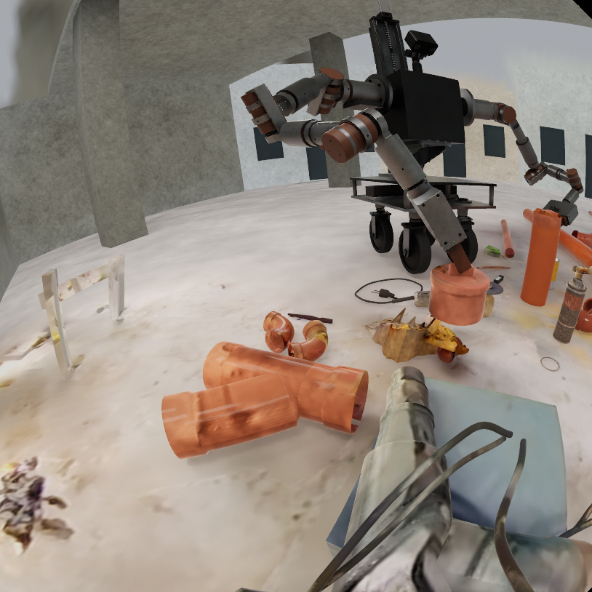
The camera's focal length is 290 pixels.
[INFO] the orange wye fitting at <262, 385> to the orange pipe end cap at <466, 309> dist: 37.7 cm
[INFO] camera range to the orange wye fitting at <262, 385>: 47.2 cm
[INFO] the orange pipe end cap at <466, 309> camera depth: 44.4 cm
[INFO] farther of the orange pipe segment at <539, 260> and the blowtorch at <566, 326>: the orange pipe segment
